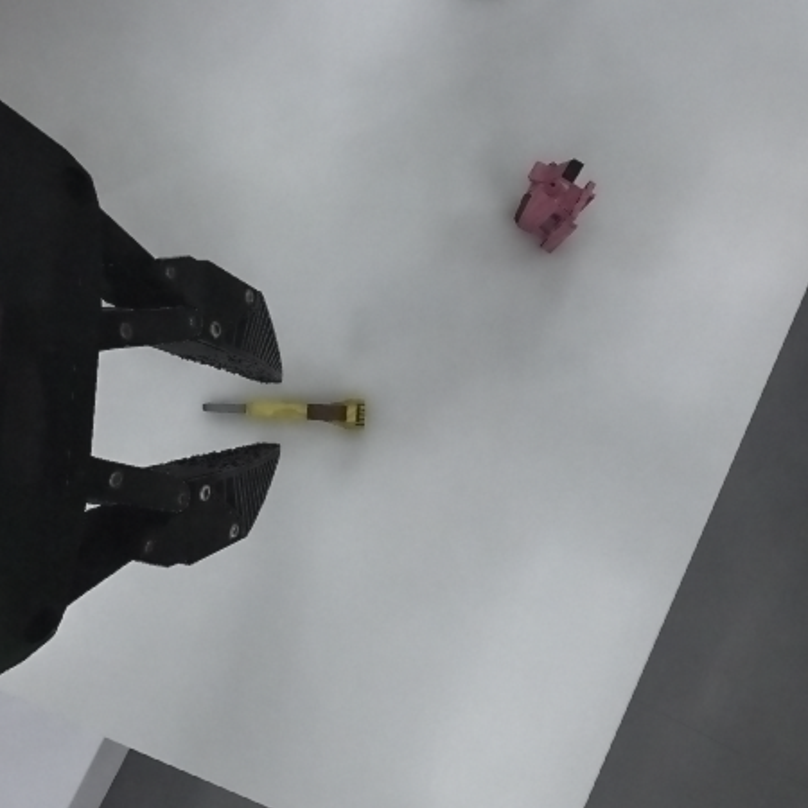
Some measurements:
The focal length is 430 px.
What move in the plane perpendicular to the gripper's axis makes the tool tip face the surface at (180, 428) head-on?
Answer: 7.2 centimetres to the left, 0.8 centimetres down
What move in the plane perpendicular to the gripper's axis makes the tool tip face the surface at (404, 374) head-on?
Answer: 5.5 centimetres to the right, 2.5 centimetres up
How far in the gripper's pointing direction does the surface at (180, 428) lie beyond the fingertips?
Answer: roughly 3.4 centimetres
